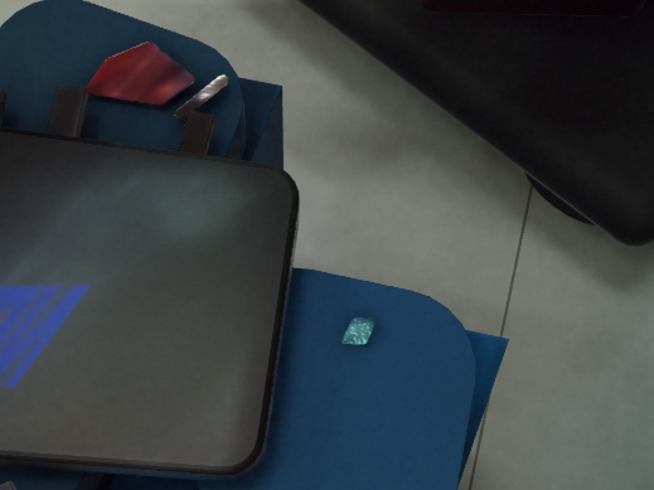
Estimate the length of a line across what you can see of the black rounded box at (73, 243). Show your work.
Real size ~ 17.0 cm
Endpoints: (73, 87), (73, 470)
Size in pixels = 470 - 87 = 383 px
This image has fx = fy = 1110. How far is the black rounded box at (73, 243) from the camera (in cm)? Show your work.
Depth = focal length * real size / size in pixels = 1110 * 17.0 / 383 = 49.3 cm
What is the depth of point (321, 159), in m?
0.87
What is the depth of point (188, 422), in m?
0.44
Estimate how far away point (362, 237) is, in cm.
85.2
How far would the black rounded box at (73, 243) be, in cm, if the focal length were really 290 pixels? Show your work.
Depth = focal length * real size / size in pixels = 290 * 17.0 / 383 = 12.9 cm
